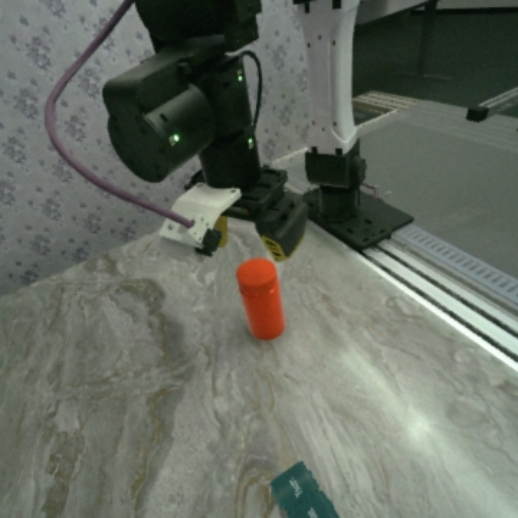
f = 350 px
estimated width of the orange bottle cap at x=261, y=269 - 4.8 centimeters.
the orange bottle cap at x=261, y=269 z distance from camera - 43.9 centimeters.
